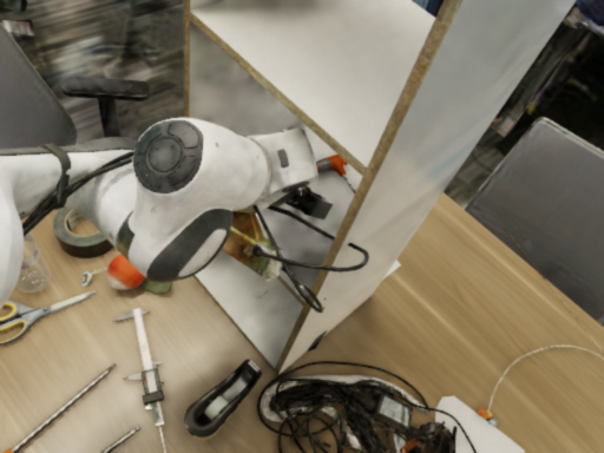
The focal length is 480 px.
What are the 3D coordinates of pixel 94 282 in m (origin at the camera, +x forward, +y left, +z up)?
(0.988, 0.429, -0.116)

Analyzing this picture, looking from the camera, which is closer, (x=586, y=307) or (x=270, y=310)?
(x=270, y=310)

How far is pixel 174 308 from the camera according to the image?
0.990 meters

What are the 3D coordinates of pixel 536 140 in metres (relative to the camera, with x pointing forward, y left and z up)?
(1.165, -0.572, 0.209)

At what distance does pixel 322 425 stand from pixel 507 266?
0.647 meters

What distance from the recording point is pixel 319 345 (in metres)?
1.006

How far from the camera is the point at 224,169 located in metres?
0.448

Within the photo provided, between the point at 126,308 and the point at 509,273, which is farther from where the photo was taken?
the point at 509,273

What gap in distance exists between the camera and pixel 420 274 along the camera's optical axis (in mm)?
1161

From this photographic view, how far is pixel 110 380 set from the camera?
88.6cm

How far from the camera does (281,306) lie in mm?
1023

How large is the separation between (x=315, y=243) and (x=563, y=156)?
74.3 centimetres

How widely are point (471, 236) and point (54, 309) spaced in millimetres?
998

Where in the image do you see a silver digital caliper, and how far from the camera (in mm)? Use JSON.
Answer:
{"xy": [149, 368], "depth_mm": 904}

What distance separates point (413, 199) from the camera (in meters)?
0.666

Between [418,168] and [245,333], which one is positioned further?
[245,333]

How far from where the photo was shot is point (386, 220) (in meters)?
0.633

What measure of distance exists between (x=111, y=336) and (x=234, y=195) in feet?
1.946

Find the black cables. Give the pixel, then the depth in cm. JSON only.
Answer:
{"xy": [313, 394], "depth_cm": 91.5}

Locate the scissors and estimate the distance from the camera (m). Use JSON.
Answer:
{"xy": [32, 317], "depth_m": 0.913}
